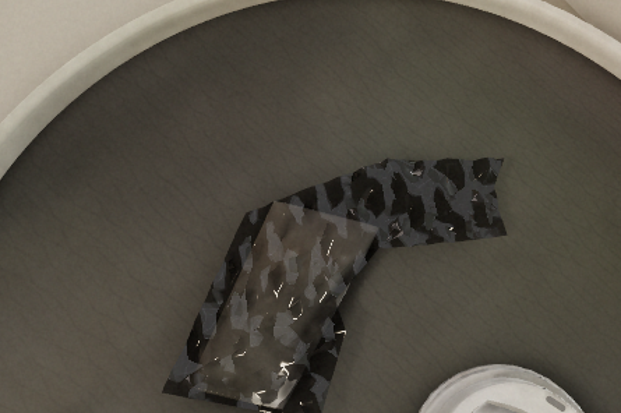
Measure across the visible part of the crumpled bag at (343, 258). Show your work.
Real size ≈ 15.3 cm
Endpoints: (209, 401), (436, 160)
Size in pixels = √((436 − 209)² + (401 − 160)²) = 331 px
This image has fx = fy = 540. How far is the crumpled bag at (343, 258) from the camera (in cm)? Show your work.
Distance from the camera = focal length × real size ÷ size in pixels = 540 × 15.3 ÷ 331 = 25.0 cm
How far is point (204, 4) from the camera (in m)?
0.291
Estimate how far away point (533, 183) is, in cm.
29.1
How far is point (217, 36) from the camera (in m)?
0.297
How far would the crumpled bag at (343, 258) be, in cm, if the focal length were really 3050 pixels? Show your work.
Distance from the camera = focal length × real size ÷ size in pixels = 3050 × 15.3 ÷ 331 = 141.0 cm
